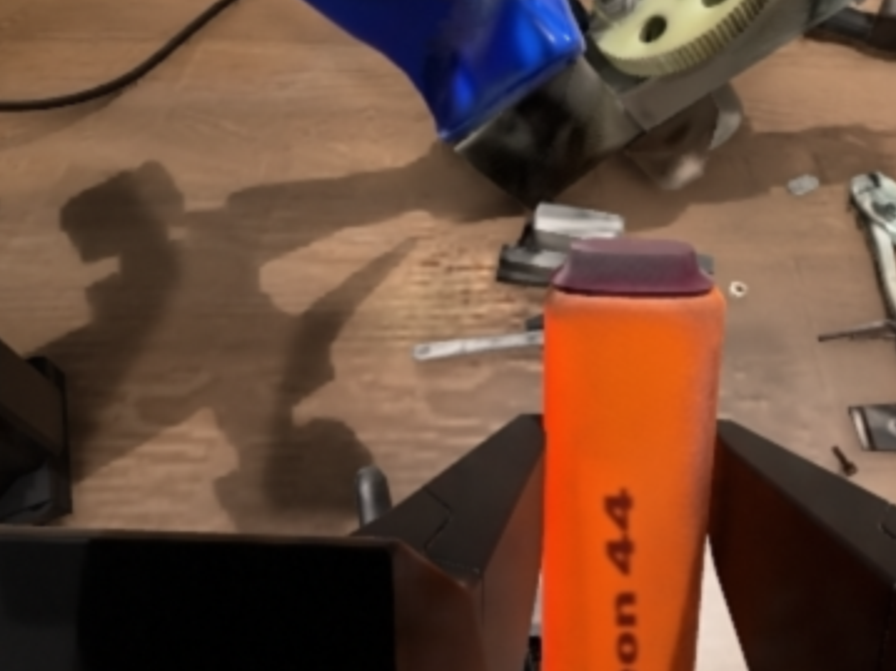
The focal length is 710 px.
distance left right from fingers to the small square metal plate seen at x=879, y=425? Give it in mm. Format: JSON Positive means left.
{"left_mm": -113}

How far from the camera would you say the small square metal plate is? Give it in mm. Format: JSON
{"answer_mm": 268}

